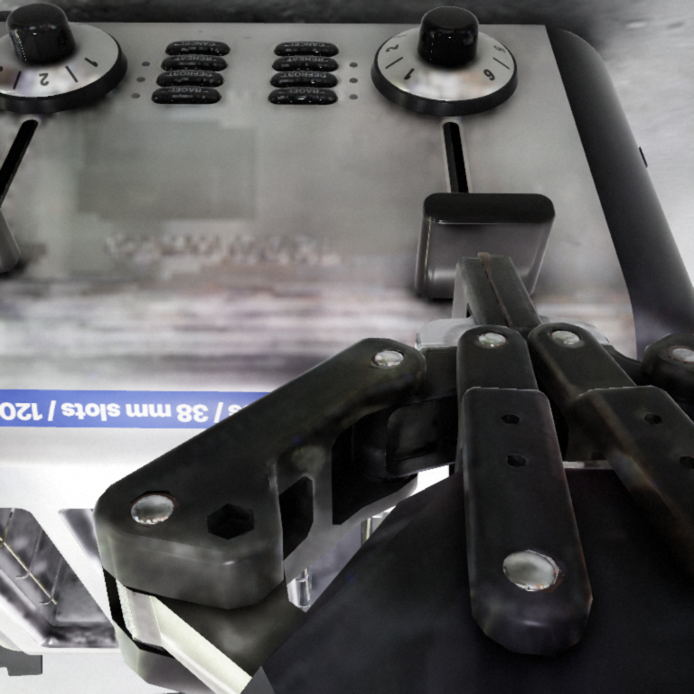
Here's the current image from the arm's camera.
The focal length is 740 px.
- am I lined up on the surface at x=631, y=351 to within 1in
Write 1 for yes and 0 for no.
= 0
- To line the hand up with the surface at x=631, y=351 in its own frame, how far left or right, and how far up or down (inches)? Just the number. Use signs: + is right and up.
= (1.7, -0.8)
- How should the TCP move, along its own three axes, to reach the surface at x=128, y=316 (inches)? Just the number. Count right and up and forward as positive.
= (-3.4, -0.6, 0.7)
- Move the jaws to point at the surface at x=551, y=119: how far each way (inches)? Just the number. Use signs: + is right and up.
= (1.5, 0.7)
